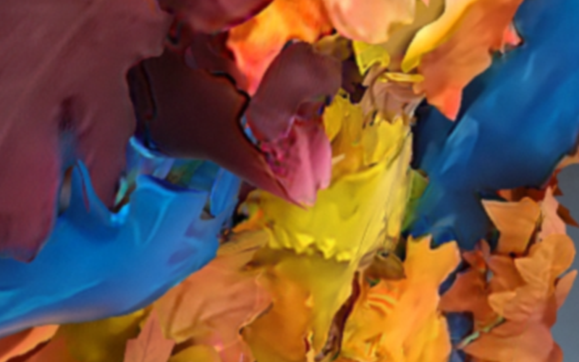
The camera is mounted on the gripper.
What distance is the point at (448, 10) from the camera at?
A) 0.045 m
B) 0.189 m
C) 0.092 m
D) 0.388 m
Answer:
D
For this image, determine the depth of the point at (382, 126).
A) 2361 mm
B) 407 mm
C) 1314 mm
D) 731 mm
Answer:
B
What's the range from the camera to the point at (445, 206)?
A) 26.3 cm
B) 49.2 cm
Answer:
B
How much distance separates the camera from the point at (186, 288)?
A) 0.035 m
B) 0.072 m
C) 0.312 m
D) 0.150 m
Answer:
C
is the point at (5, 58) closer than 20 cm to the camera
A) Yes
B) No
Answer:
A
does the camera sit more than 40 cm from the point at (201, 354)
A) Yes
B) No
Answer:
B
